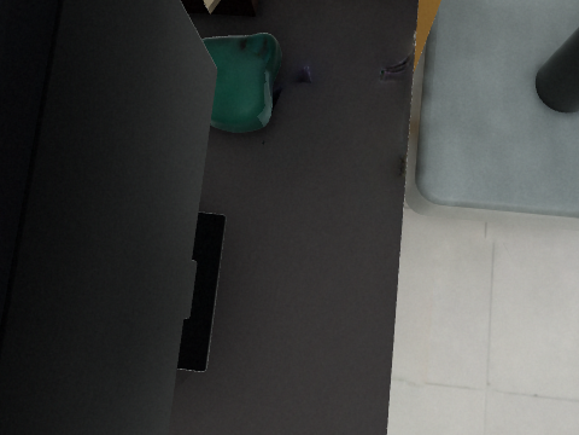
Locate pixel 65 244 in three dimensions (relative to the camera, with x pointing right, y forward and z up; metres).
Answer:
(-0.112, 0.255, -0.014)

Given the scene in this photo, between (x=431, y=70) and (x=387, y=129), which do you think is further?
(x=431, y=70)

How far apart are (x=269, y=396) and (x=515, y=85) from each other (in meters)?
0.866

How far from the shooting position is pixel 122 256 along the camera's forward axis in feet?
1.062

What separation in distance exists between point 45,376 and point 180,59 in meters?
0.248

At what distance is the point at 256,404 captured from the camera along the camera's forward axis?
1.984 ft

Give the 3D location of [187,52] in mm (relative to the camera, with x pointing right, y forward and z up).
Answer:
(-81, 407, 132)

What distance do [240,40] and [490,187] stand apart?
697mm

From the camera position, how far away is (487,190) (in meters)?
1.072

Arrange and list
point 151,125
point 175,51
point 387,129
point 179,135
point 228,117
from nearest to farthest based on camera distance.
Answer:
1. point 151,125
2. point 175,51
3. point 179,135
4. point 228,117
5. point 387,129

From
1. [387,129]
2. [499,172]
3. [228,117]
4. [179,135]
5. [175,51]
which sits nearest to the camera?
[175,51]

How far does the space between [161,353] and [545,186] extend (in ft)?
3.038

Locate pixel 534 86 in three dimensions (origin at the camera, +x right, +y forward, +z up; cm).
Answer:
(52.7, 109.2, 28.1)

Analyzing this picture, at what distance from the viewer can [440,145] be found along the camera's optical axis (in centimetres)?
109.3

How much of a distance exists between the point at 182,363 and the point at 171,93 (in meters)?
0.350

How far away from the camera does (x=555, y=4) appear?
1112mm

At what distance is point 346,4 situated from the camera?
65.9 cm

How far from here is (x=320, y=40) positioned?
65.6cm

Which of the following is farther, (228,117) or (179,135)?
(228,117)

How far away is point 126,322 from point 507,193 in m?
0.930

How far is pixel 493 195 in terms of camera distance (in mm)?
1070

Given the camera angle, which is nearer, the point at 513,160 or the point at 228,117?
the point at 228,117

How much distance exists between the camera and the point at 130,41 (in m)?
0.304
